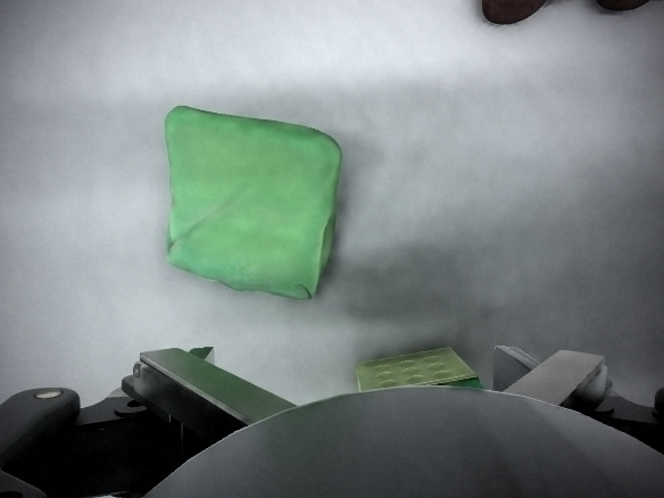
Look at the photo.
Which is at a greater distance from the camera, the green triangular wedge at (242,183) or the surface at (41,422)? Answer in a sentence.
Out of the green triangular wedge at (242,183) and the surface at (41,422), the one further from the camera is the green triangular wedge at (242,183).

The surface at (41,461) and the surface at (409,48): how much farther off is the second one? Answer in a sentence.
The camera's distance to the surface at (409,48) is greater than its distance to the surface at (41,461) by 18.3 centimeters.

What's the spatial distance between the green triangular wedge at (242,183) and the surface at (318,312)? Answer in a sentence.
Measured point to point, the green triangular wedge at (242,183) and the surface at (318,312) are 9.4 centimeters apart.

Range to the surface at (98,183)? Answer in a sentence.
Seen from the camera, the surface at (98,183) lies at a depth of 29.8 centimeters.

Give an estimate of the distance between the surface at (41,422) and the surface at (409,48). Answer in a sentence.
The distance of the surface at (41,422) from the surface at (409,48) is about 25.4 centimeters.

